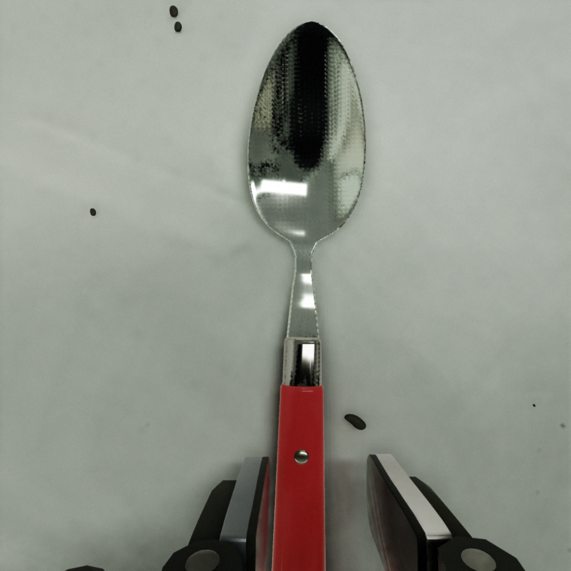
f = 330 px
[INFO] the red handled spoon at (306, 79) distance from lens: 10 centimetres
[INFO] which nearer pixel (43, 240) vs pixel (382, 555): pixel (382, 555)
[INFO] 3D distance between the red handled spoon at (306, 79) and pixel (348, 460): 12 centimetres
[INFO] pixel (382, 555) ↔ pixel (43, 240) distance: 14 centimetres
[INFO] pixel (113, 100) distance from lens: 12 centimetres
